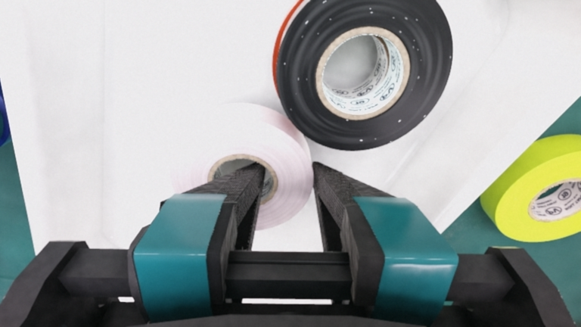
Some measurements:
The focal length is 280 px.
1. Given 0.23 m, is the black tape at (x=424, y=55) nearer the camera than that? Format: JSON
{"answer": true}
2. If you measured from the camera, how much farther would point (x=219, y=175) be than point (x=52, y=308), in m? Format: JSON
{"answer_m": 0.085}
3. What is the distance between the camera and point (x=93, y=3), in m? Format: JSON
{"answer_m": 0.125}
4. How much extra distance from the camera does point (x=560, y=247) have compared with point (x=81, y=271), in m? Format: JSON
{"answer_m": 0.149}
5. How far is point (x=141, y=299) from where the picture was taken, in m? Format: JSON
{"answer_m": 0.078}
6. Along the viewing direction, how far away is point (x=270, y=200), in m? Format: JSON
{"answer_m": 0.158}
